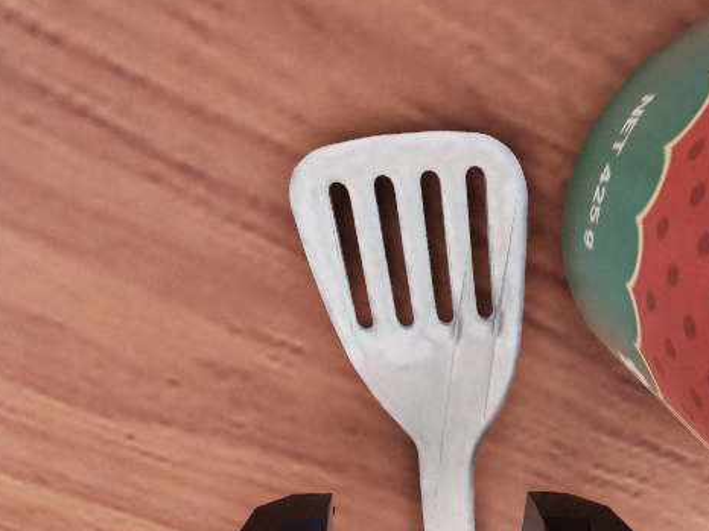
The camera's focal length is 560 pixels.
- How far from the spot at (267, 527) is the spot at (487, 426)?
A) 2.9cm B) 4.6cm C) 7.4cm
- B)
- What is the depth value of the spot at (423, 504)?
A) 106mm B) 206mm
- A)
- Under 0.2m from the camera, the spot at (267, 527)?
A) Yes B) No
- A)
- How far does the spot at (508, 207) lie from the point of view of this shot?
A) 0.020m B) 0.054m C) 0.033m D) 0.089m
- D)
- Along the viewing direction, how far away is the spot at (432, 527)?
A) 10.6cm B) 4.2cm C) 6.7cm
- A)
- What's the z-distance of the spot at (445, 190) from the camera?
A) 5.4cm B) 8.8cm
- B)
